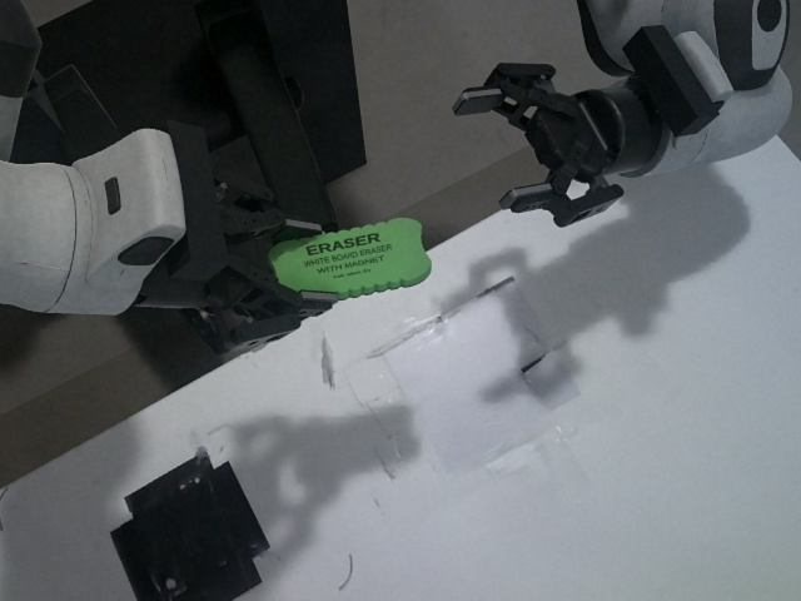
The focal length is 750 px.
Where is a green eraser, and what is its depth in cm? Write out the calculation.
Position in the image: (373, 248)
Opposite edges: (343, 230), (357, 297)
Size in pixels = √((357 − 343)² + (297 − 230)²) = 68 px
True size ≈ 5.5 cm
Depth = focal length × true size / size in pixels = 750 × 5.5 / 68 = 60.7 cm
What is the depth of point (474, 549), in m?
0.780
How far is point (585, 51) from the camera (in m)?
1.770
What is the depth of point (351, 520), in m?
0.803
